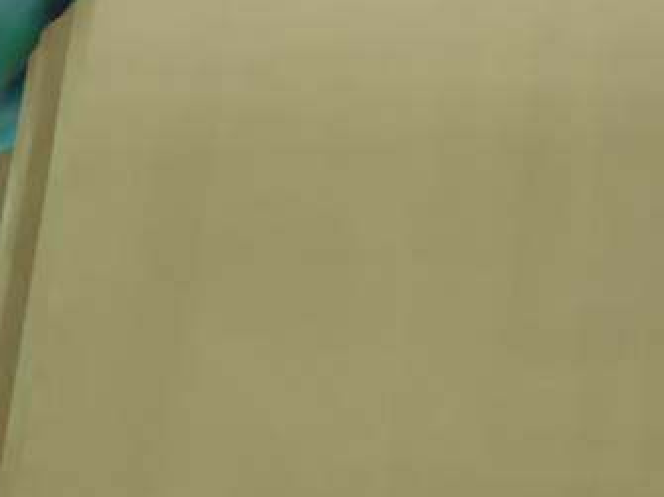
Question: Along the viewing direction, how far away is the spot at pixel (579, 145) in inches? Tell me briefly.
Answer: Estimated at 3.0 in.

Question: What's the straight distance from the spot at pixel (579, 145) over to the spot at pixel (322, 379) in inches? Tell me briefly.
Answer: Looks like 0.7 in.

Question: What's the distance from my viewpoint to the spot at pixel (201, 167) in inches? Tell me briefly.
Answer: Depth: 3.0 in.

